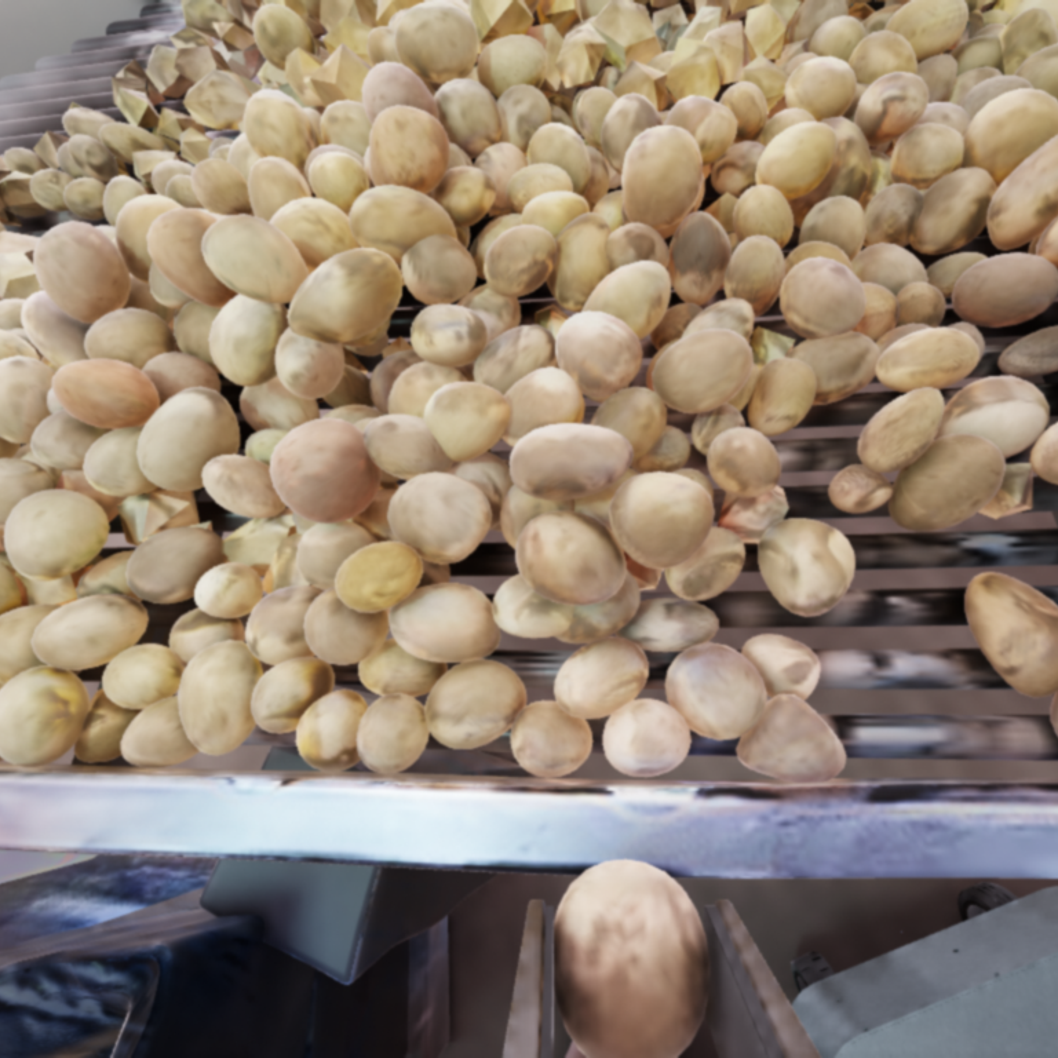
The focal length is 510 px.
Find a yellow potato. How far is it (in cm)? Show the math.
Position in the image: (375, 565)
Edges: (339, 596), (420, 556)
Size in pixels = √((420 - 339)² + (596 - 556)²) = 90 px
Actual size ≈ 3.9 cm
Distance = focal length · actual size / size in pixels = 510 · 3.9 / 90 = 22.1 cm
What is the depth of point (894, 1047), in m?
0.568
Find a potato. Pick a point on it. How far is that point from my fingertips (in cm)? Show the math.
Where the fingertips would meet: at (630, 958), depth ≈ 13.4 cm
Potato: at (321, 458), depth ≈ 22.0 cm
Forward = object depth - fingertip depth = 22.0 - 13.4 = 8.6 cm
Right of the fingertips ≈ -12.1 cm
Down from the fingertips ≈ -14.3 cm
Distance = √(forward² + right² + down²) = √(8.6² + (-12.1)² + (-14.3)²) = 20.6 cm
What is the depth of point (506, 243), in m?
0.275
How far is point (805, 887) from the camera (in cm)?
92.1
